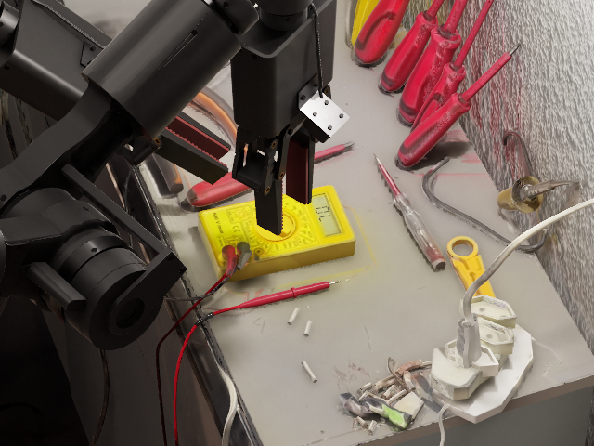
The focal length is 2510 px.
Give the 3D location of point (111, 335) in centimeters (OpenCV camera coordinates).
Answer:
(-12.7, 7.8, 172.7)

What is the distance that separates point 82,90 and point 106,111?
30.0 cm

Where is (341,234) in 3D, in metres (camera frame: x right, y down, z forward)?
(0.039, 0.010, 2.214)

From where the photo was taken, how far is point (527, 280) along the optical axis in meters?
2.210

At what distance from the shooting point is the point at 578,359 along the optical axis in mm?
2151

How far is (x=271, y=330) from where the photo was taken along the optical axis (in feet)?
7.120

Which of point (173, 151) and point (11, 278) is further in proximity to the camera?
point (173, 151)

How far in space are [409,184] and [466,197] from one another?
2.10 inches

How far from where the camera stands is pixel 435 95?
2.274 m

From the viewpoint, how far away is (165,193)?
2277mm

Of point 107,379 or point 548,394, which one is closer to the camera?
point 548,394

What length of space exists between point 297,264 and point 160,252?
50.3 cm

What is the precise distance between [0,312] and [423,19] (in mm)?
581

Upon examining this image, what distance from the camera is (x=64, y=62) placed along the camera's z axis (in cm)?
208.1

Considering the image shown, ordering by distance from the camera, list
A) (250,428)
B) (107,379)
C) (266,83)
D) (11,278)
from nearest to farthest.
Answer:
1. (11,278)
2. (266,83)
3. (250,428)
4. (107,379)

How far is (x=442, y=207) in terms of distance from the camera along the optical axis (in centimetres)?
226.4

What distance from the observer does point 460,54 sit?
2.256 metres
